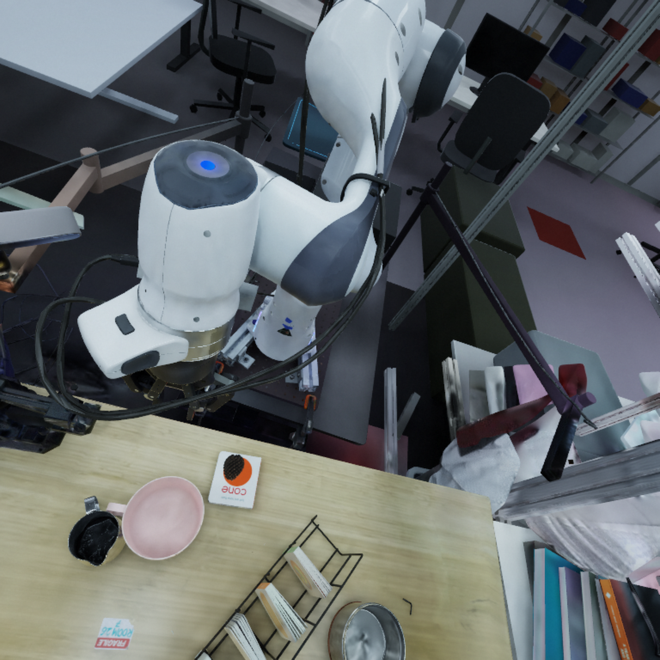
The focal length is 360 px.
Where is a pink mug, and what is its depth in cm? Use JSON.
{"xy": [167, 507], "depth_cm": 67.7}
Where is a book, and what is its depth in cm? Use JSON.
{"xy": [545, 560], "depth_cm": 85.9}
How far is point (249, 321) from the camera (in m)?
0.949
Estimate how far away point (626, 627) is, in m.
0.740
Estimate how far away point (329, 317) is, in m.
1.126
